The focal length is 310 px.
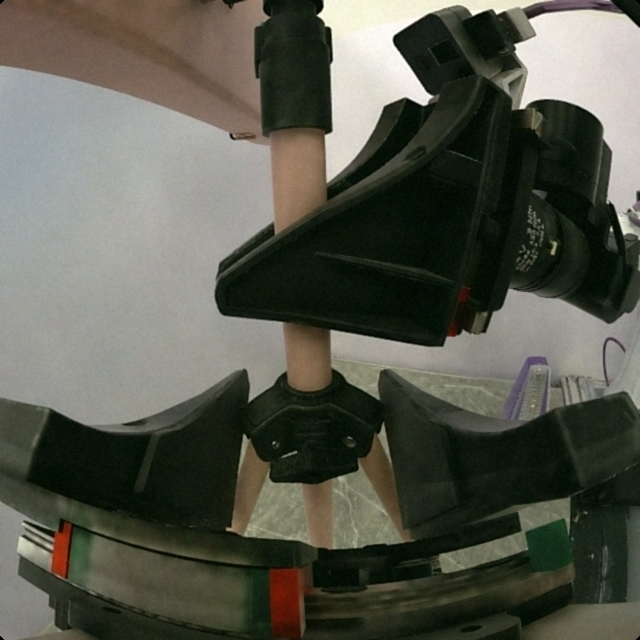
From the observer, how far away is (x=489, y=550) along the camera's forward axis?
0.33 metres

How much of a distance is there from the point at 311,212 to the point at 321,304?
3.1 centimetres

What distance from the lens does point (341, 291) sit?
0.350 feet

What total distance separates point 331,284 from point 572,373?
0.84m

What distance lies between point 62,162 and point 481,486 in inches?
22.49

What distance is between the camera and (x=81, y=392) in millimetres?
385

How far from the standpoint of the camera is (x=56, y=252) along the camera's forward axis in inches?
13.25

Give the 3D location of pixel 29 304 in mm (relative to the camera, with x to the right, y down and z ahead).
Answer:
(-419, -22, 307)

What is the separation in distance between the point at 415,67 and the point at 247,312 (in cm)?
15.3

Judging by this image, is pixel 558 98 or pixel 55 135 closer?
pixel 55 135

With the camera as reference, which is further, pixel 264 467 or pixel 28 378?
pixel 28 378

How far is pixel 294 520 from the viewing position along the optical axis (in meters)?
0.46

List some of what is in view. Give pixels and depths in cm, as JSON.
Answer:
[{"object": "purple metronome", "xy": [516, 387], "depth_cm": 46.0}]

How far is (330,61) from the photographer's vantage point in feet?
0.26

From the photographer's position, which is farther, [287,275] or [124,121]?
[124,121]

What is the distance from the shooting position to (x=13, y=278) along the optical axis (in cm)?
28.1

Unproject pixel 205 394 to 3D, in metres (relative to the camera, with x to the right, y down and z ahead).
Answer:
(-0.042, 0.027, 0.105)

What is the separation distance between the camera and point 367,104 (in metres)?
0.58
